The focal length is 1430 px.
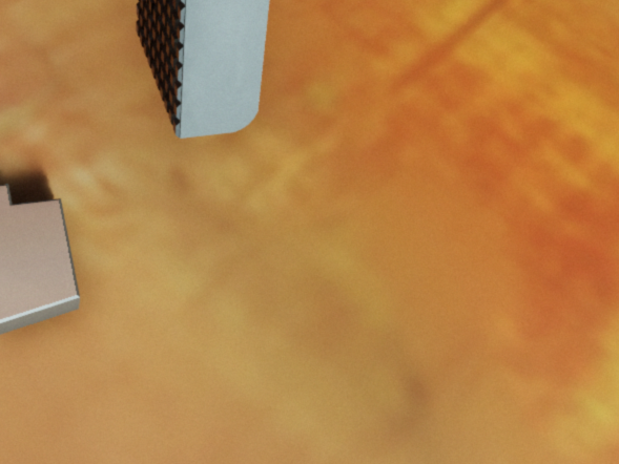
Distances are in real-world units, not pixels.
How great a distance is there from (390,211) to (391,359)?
2.0 centimetres

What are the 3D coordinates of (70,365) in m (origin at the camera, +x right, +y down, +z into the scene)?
(-0.026, 0.014, 0.152)

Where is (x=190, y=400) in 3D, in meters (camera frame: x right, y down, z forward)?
(-0.013, 0.018, 0.153)

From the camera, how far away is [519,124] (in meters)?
0.181

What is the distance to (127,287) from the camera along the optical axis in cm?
15.9

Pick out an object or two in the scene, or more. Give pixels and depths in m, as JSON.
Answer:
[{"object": "small notched block", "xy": [15, 265], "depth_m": 0.153}]

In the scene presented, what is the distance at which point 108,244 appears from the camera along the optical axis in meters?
0.161

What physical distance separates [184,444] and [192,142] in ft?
0.128

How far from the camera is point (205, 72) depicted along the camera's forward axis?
0.127 m

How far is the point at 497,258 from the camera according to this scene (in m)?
0.170

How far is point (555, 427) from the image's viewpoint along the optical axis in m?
0.160

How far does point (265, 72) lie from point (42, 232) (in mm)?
38

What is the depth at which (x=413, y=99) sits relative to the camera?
0.590 feet

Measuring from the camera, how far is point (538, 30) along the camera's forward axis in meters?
0.189
